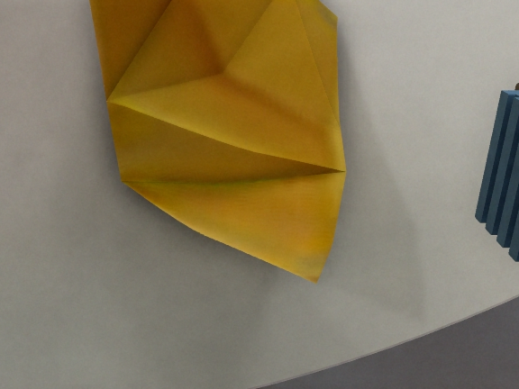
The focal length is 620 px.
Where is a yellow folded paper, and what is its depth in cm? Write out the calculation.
Location: (228, 149)
Opposite edges: (113, 141), (342, 141)
Span in pixels = 342 - 113 = 229 px
Actual span ~ 5.1 cm
Depth = focal length * actual span / span in pixels = 620 * 5.1 / 229 = 13.8 cm
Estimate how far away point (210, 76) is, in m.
0.143
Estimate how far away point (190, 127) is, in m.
0.132
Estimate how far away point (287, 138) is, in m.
0.132
